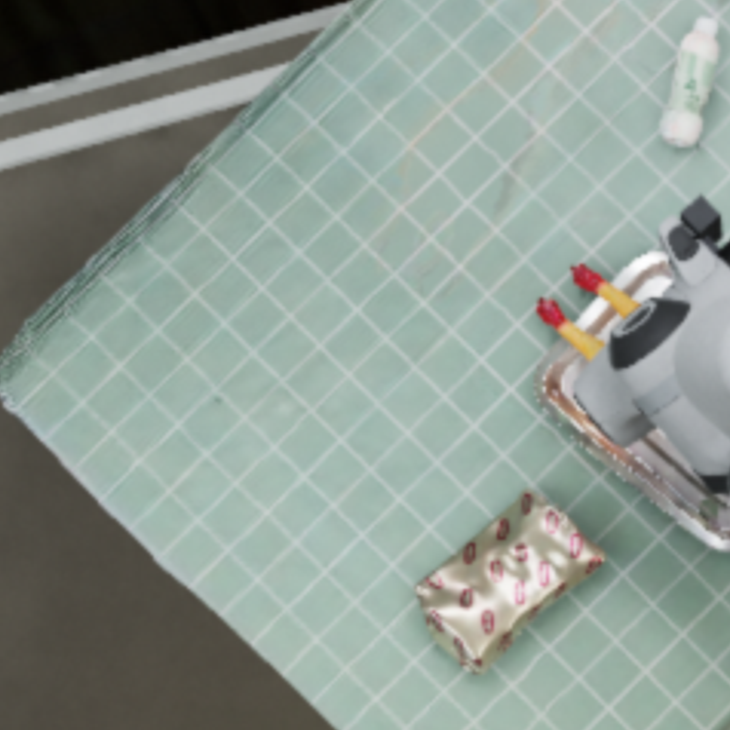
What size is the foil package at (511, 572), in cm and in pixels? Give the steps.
Actual span ≈ 16.1 cm
Opposite edges: (437, 640), (570, 519)
Span in the image = √((570 − 437)² + (640 − 519)²) = 180 px
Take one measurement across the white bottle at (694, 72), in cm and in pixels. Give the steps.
Actual span ≈ 10.5 cm
Opposite edges: (676, 143), (705, 34)
Span in the image = √((705 − 676)² + (143 − 34)²) = 113 px
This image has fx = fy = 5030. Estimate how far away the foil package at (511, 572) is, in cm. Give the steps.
Depth = focal length × actual span / span in the image = 5030 × 16.1 / 180 = 449.9 cm
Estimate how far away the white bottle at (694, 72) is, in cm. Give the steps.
Depth = focal length × actual span / span in the image = 5030 × 10.5 / 113 = 467.4 cm
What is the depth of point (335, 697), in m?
4.547
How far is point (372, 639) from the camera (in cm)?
455.6
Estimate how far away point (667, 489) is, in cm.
456.7
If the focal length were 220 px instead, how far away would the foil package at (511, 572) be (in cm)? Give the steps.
Depth = focal length × actual span / span in the image = 220 × 16.1 / 180 = 19.7 cm
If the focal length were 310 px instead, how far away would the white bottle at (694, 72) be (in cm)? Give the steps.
Depth = focal length × actual span / span in the image = 310 × 10.5 / 113 = 28.8 cm
